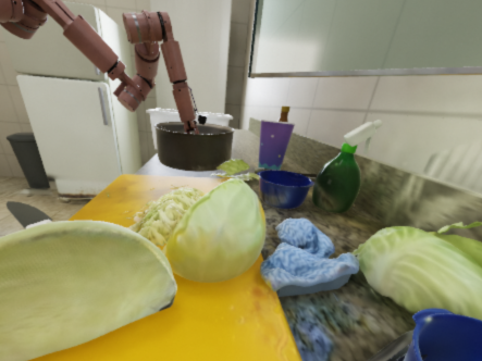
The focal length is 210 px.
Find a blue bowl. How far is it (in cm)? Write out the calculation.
Position in the image: (295, 193)
Endpoints: (259, 189), (309, 189)
Apparent span = 309 - 259 = 50 px
Actual span ≈ 9.8 cm
Distance = focal length × actual span / apparent span = 210 × 9.8 / 50 = 41.2 cm
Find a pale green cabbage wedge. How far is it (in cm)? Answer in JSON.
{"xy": [232, 224], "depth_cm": 20.7}
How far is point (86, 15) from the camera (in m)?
1.561
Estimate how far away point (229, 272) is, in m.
0.219
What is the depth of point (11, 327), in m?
0.136
